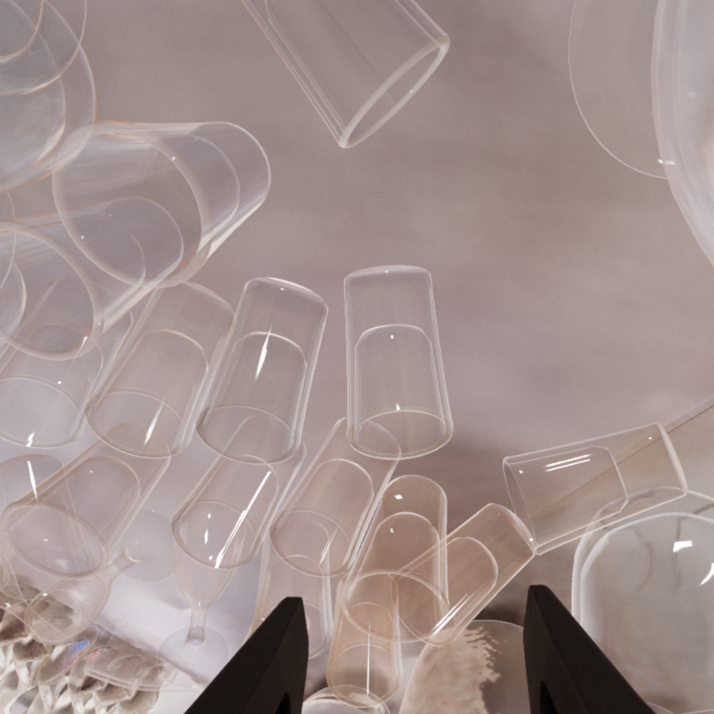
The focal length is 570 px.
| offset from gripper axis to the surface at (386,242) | 1 cm left, 4 cm up |
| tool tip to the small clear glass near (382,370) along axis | 7 cm |
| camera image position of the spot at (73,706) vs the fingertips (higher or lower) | lower |
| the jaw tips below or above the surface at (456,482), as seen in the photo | below |
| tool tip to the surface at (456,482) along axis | 10 cm |
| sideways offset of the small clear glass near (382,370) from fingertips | 1 cm left |
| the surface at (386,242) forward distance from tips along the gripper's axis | 10 cm |
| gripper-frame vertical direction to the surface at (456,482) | down |
